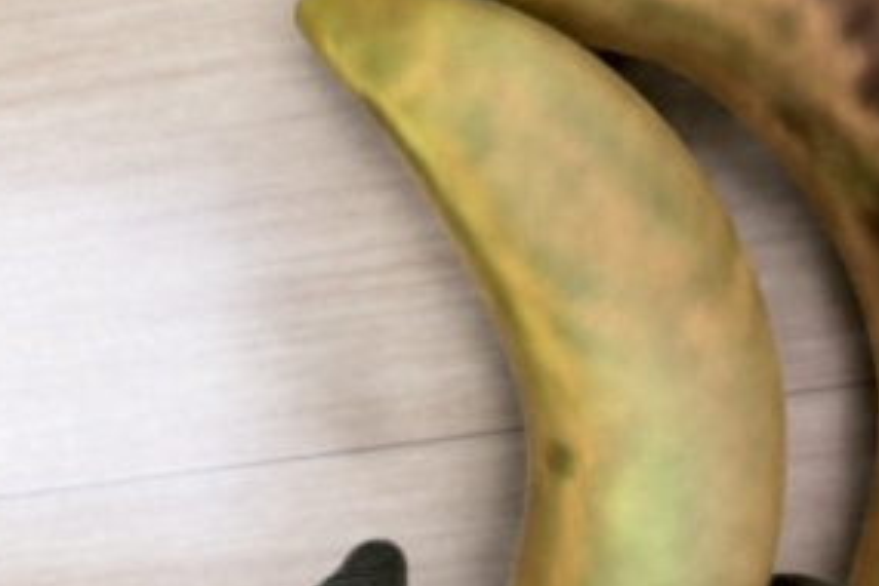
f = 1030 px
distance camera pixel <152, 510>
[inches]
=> 7.3 inches
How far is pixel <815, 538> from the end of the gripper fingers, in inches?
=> 1.9 inches
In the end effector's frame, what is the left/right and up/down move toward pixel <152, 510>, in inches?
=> left 2.8 inches, up 0.2 inches
